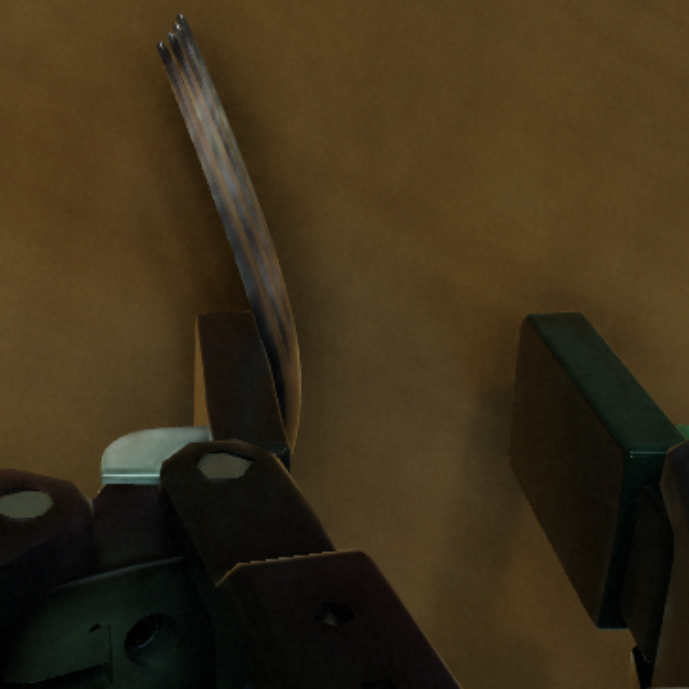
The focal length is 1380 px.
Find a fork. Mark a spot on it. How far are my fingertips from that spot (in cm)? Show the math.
Where the fingertips would meet: at (384, 385), depth: about 17.3 cm
Fork: at (279, 336), depth: about 16.1 cm
Forward = object depth - fingertip depth = 16.1 - 17.3 = -1.2 cm
Right of the fingertips: about -1.4 cm
Down from the fingertips: about -0.6 cm
Distance = sqrt(forward^2 + right^2 + down^2) = sqrt((-1.2)^2 + (-1.4)^2 + (-0.6)^2) = 1.9 cm
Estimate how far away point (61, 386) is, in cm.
18.4
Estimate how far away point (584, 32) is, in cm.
16.5
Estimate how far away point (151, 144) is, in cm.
17.0
